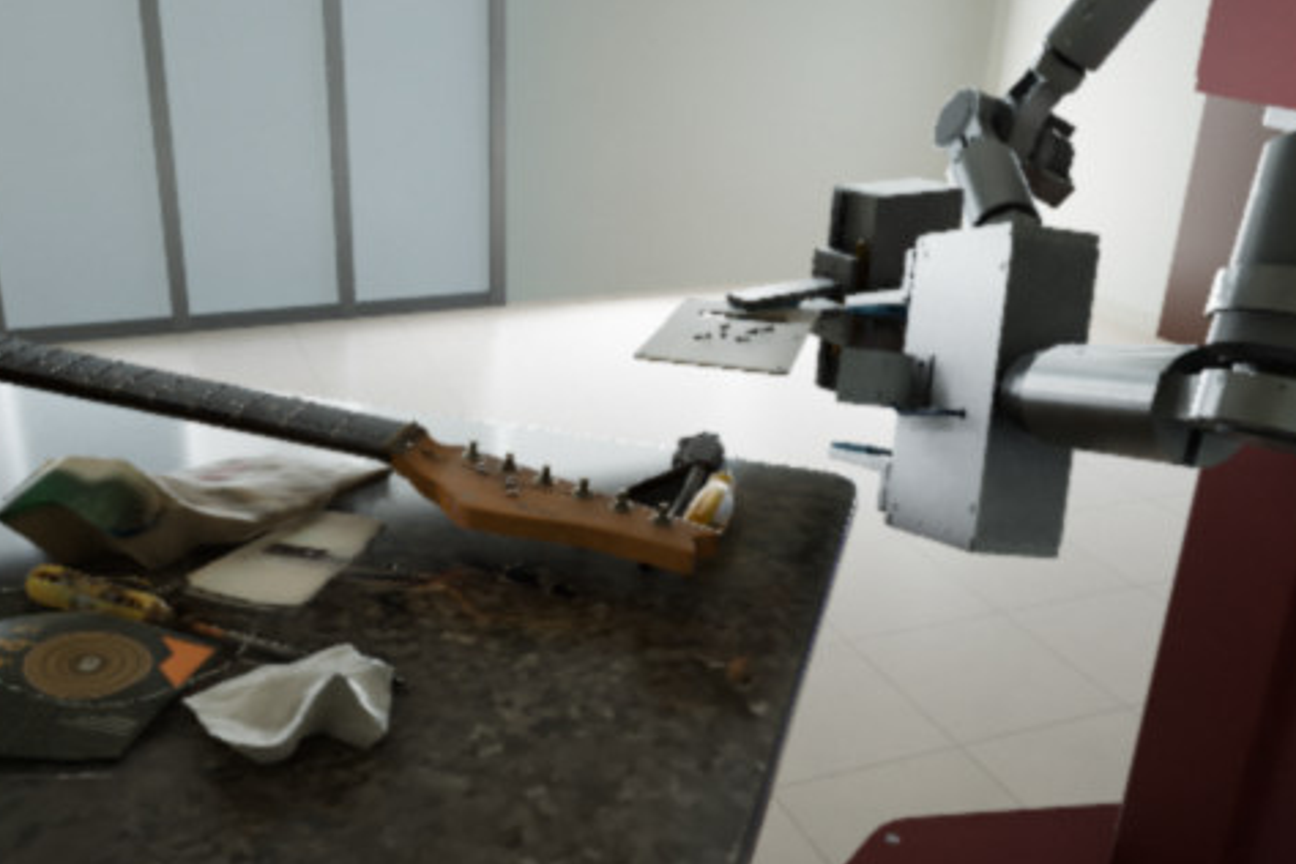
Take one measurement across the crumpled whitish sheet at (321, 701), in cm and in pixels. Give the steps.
True size ≈ 8.4 cm
Endpoints: (199, 719), (390, 691)
Size in the image = √((390 − 199)² + (719 − 691)²) = 193 px
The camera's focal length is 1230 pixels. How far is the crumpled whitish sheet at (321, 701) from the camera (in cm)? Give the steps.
Depth = focal length × true size ÷ size in the image = 1230 × 8.4 ÷ 193 = 53.5 cm
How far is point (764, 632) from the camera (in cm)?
65.9
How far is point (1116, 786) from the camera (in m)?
1.782
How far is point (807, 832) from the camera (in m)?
1.669
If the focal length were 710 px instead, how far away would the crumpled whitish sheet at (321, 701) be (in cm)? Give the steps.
Depth = focal length × true size ÷ size in the image = 710 × 8.4 ÷ 193 = 30.9 cm
